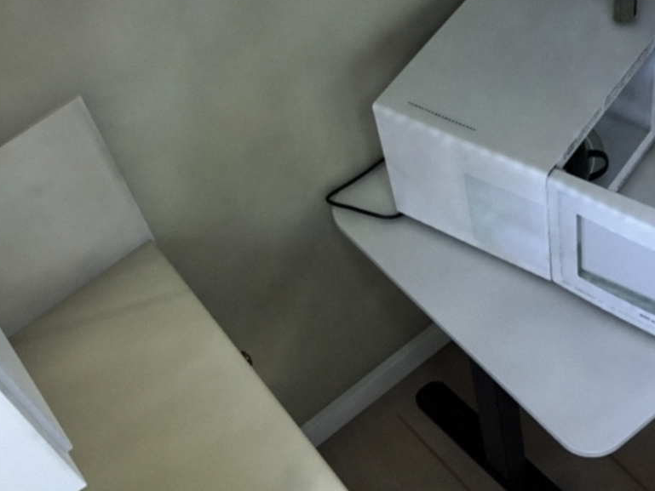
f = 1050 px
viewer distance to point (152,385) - 1.72 m
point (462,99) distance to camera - 1.83 m
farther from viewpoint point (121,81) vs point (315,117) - point (315,117)
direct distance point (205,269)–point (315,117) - 0.36 m
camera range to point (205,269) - 2.08 m
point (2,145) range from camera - 1.63 m
